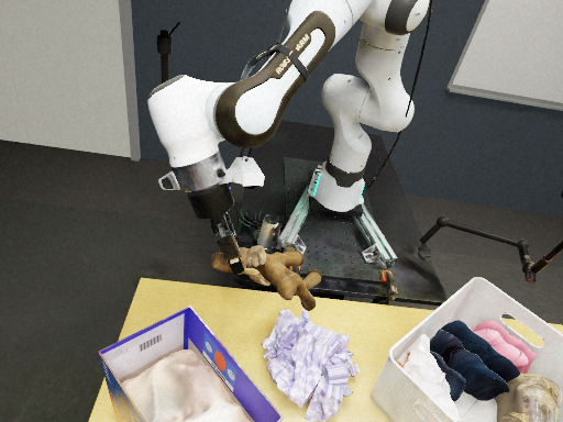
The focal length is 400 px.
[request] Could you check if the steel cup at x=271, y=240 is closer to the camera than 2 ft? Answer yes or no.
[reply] No
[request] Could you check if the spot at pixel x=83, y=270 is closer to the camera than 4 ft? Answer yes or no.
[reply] No
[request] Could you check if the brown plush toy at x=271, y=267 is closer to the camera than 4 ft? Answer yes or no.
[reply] Yes
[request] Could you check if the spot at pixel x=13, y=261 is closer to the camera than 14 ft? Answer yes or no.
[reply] Yes
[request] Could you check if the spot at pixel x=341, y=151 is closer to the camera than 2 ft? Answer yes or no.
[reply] No
